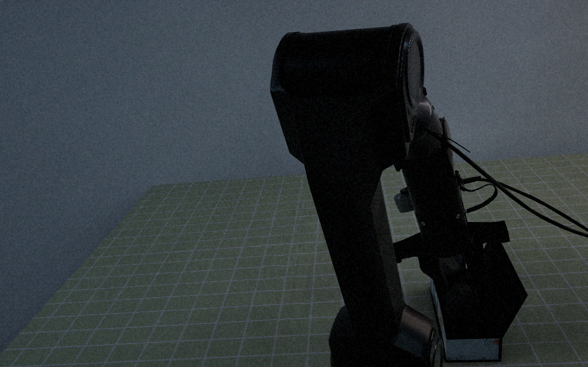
Operator: Compute the depth of the point at (244, 313) in camera coordinates. Answer in feet. A rough figure will do. Leave out the unit.
Robot: 3
Operator: what is distance of the point at (33, 93) to the camera
Answer in feet. A rough figure will do. Leave out the unit.
Robot: 4
Operator: Range to the point at (230, 110), in feet? A rough figure will do. Leave out the unit.
Robot: 4
Operator: How far does the camera sit from the point at (183, 200), in feet? A rough figure will do. Leave out the unit.
Robot: 4
Operator: For this image, determine the depth of the point at (503, 203). Answer in feet. A rough figure will do. Leave out the unit.
Robot: 4
Operator: camera distance: the point at (520, 167) less than the point at (503, 359)? (Y/N)
Robot: N
Operator: Checking: how far is the point at (503, 203) from the point at (230, 110), in feet? A rough figure will do. Leave out the unit.
Robot: 2
